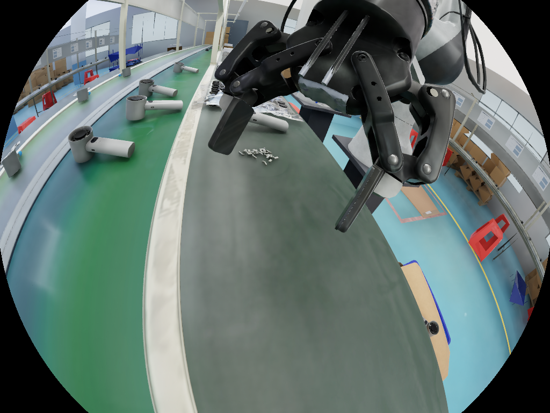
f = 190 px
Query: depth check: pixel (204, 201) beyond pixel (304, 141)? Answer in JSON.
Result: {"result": false}
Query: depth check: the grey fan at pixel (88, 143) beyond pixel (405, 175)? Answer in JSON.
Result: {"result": true}
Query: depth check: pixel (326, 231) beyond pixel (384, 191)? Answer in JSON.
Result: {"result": true}
